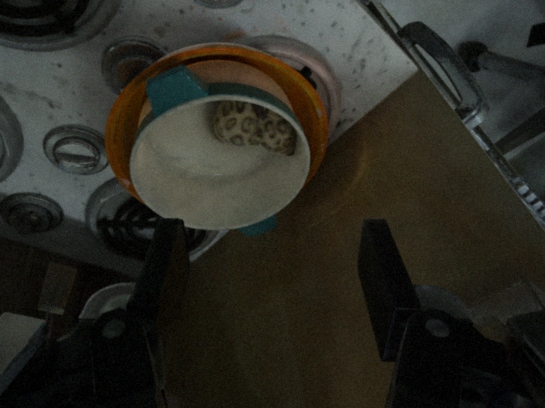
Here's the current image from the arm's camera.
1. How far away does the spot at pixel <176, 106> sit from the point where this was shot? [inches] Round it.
About 10 inches.
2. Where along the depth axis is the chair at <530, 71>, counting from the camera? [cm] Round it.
The chair at <530, 71> sits about 96 centimeters away.
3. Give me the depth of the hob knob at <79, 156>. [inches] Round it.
Close to 14 inches.
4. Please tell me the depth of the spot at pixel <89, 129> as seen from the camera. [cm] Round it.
35 centimeters from the camera.
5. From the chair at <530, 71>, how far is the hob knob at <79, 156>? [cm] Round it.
Roughly 99 centimeters in a straight line.
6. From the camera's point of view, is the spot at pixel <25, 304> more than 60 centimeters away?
no
